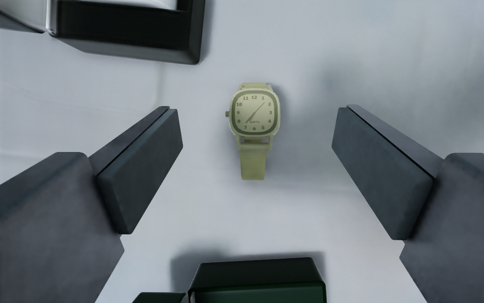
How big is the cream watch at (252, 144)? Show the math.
Real size ≈ 7.0 cm
Endpoints: (252, 82), (252, 180)
Size in the image = 180 − 82 = 98 px
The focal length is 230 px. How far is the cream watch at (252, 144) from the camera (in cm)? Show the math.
Distance from the camera = focal length × real size ÷ size in the image = 230 × 7.0 ÷ 98 = 16.4 cm
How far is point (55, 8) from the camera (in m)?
0.163
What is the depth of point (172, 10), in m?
0.161
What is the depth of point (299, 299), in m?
0.169
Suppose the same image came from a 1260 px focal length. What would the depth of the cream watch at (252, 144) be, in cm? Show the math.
Distance from the camera = focal length × real size ÷ size in the image = 1260 × 7.0 ÷ 98 = 90.0 cm
